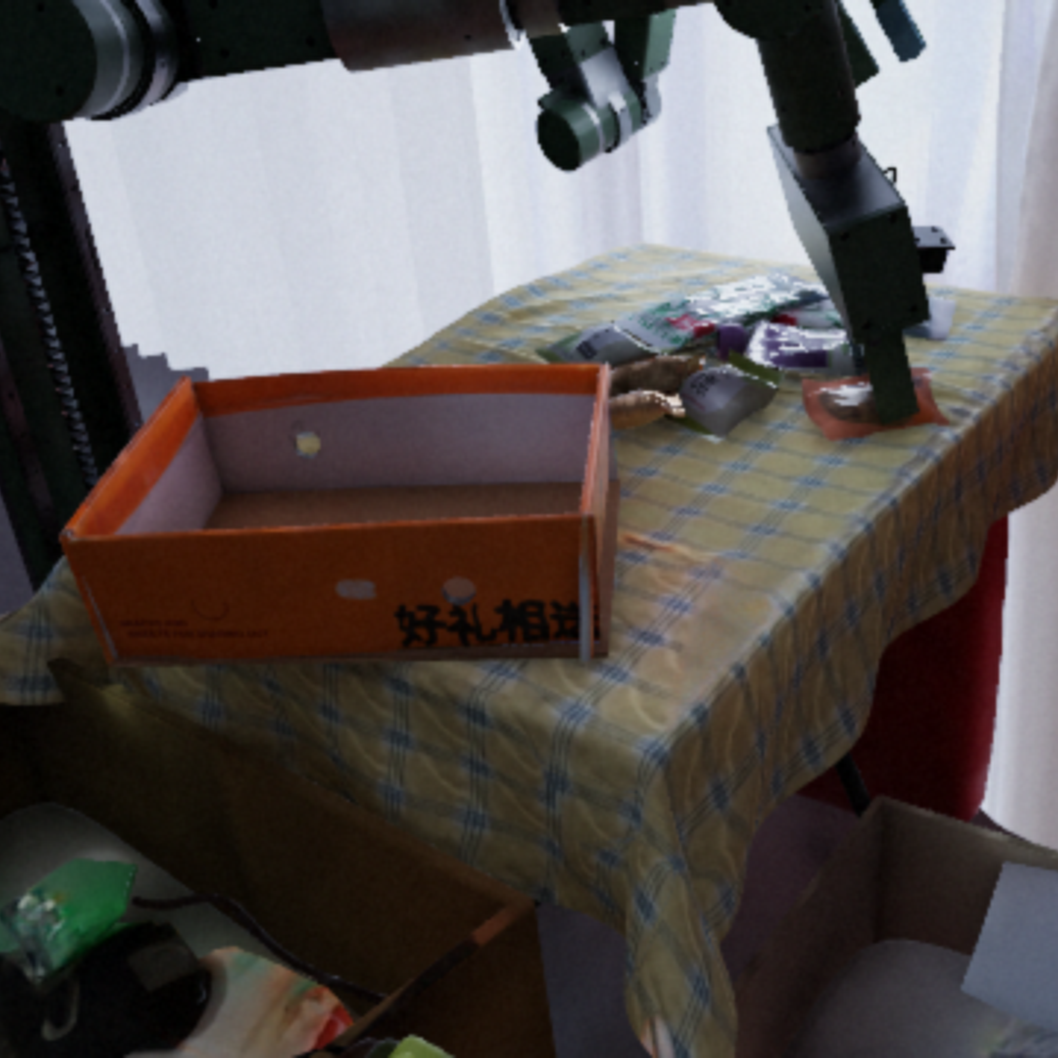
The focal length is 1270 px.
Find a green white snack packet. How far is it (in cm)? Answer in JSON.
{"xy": [733, 404], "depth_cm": 81.6}
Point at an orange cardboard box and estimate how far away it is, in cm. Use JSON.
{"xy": [521, 474], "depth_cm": 76.0}
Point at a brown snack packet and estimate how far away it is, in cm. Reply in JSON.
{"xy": [624, 415], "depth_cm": 81.0}
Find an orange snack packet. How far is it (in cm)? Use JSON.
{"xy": [833, 409], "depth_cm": 79.1}
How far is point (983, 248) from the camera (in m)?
1.161
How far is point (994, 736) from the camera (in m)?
1.275
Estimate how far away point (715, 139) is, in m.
1.384
